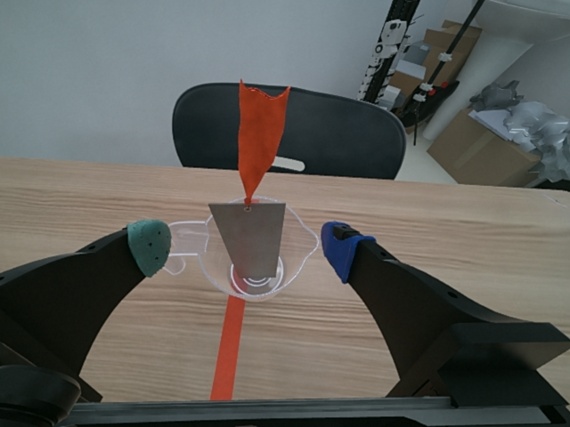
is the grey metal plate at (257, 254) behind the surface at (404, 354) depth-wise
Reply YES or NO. YES
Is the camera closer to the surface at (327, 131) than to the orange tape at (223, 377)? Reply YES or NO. NO
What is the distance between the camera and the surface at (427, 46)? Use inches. Along the camera's viewing axis, the surface at (427, 46) is 55.3 in out.
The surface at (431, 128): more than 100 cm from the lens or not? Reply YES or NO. YES
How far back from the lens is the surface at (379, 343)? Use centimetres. The distance from the camera to the surface at (379, 343) is 21.3 cm.
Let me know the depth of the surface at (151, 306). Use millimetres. The camera is separated from the surface at (151, 306) by 208 mm.
